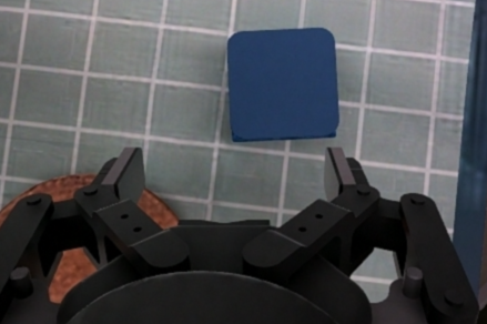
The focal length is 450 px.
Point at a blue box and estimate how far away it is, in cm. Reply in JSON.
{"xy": [276, 78], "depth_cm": 25.2}
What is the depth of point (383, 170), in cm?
30.4
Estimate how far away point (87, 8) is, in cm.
31.3
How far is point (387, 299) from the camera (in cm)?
12.6
